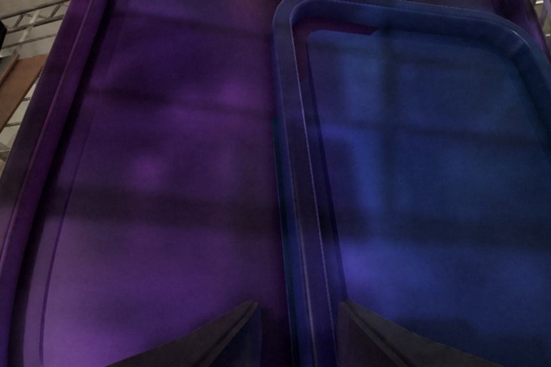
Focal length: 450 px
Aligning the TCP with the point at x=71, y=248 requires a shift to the left.
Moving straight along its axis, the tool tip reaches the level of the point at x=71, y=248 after 16 millimetres.
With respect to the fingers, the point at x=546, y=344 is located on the right.
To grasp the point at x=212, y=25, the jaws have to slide left.
